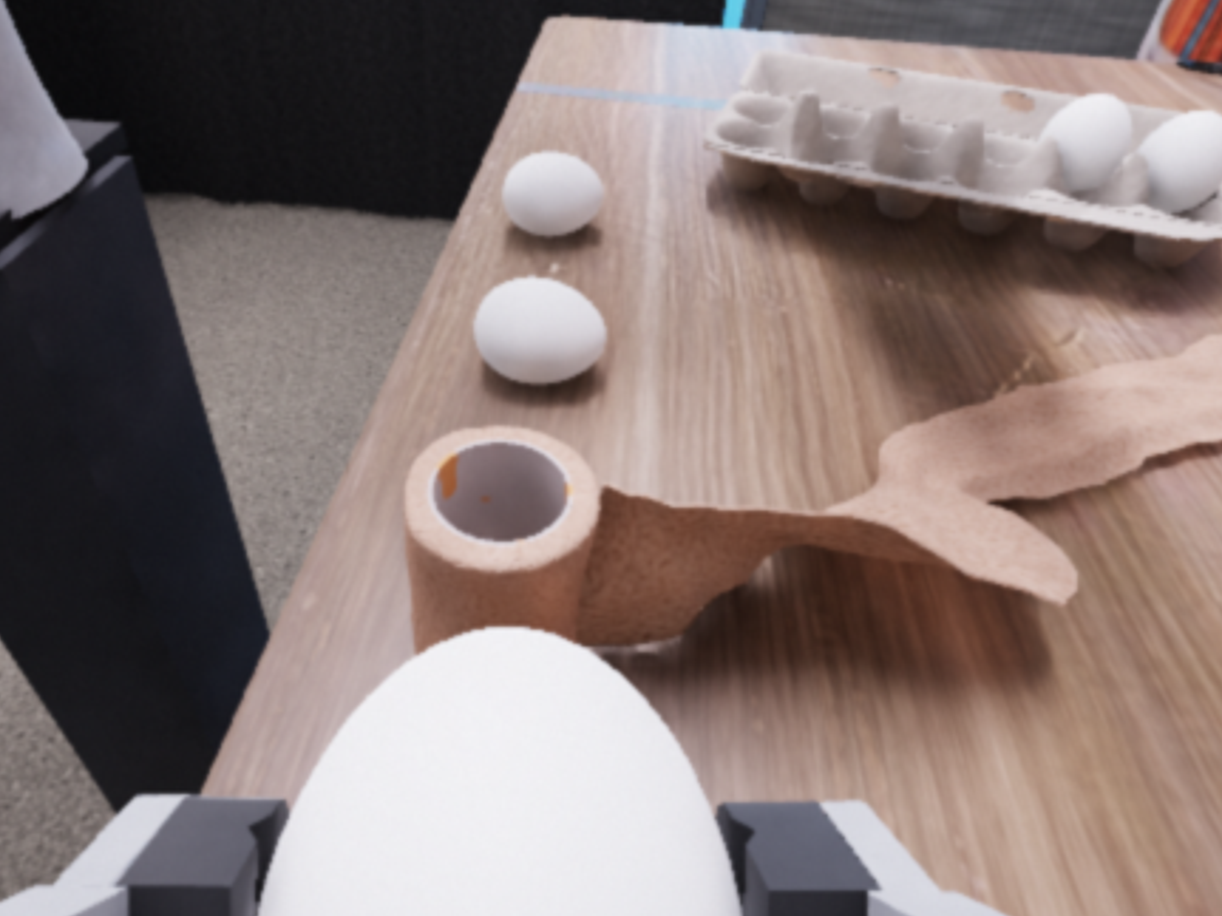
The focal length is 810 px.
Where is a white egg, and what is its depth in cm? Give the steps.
Location: (554, 347)
Edge pixels: (473, 330), (606, 330)
Span in the image = 606 - 473 = 133 px
True span ≈ 5.5 cm
Distance = focal length · true span / span in the image = 810 · 5.5 / 133 = 33.5 cm
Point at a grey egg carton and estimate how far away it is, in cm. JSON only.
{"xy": [795, 109], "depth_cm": 48.9}
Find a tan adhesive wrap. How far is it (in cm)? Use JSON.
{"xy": [500, 565], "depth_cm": 17.6}
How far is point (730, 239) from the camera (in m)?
0.457
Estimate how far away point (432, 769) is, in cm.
6.6
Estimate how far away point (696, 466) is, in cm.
31.4
